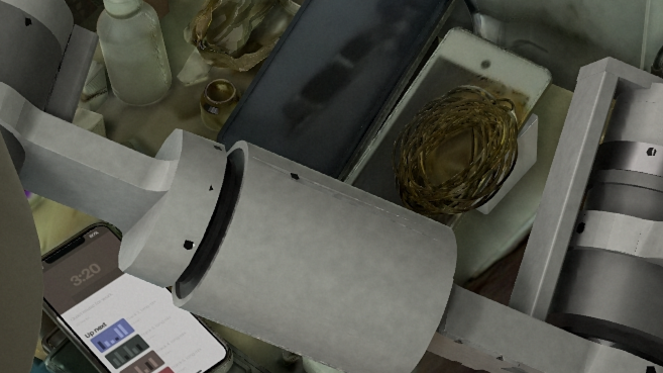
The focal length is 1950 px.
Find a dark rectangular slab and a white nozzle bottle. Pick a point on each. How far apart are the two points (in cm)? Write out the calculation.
Dark rectangular slab: pixel (355, 20), depth ≈ 116.9 cm
White nozzle bottle: pixel (146, 84), depth ≈ 119.7 cm
Gap in the image plane ≈ 13.4 cm
Depth gap = 119.7 − 116.9 = 2.8 cm
Total distance = √(gap in the image plane² + depth gap²) = √(13.4² + 2.8²) = 13.7 cm
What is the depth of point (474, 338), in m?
0.785
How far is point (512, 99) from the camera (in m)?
1.123
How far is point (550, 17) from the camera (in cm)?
116.8
